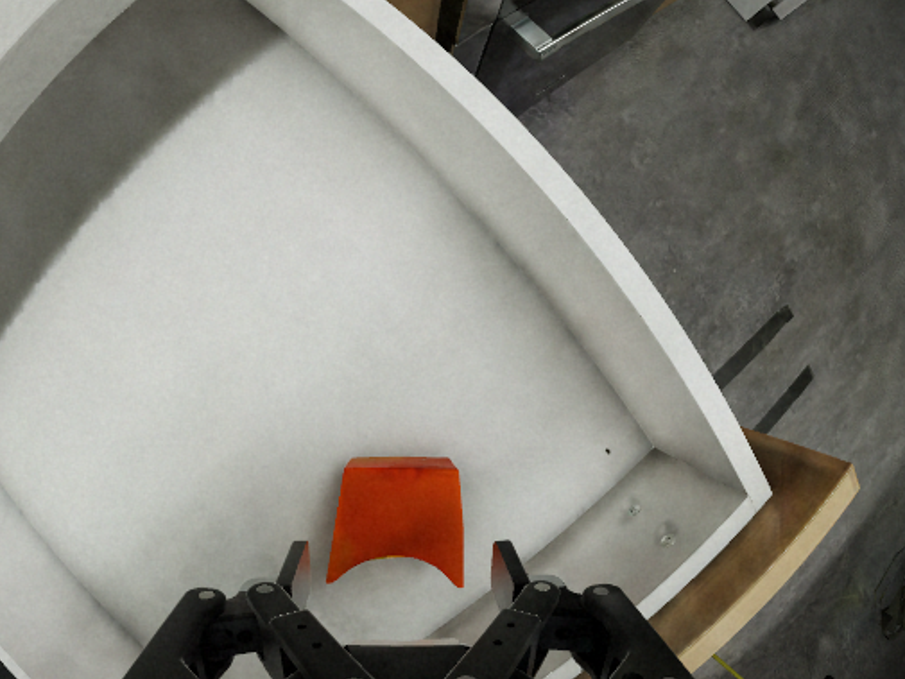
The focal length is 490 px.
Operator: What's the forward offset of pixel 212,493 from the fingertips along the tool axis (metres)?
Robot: Approx. 0.082 m.
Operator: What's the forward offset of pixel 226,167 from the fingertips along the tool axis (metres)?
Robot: Approx. 0.083 m.
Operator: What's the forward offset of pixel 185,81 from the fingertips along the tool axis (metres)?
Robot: Approx. 0.083 m.
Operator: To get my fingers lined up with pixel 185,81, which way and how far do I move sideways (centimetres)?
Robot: Should be 13.3 cm to the left.
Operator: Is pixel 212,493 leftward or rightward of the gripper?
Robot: Pixel 212,493? left.
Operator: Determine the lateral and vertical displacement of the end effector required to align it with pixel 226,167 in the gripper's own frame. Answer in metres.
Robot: Go 0.100 m to the left and 0.189 m up.
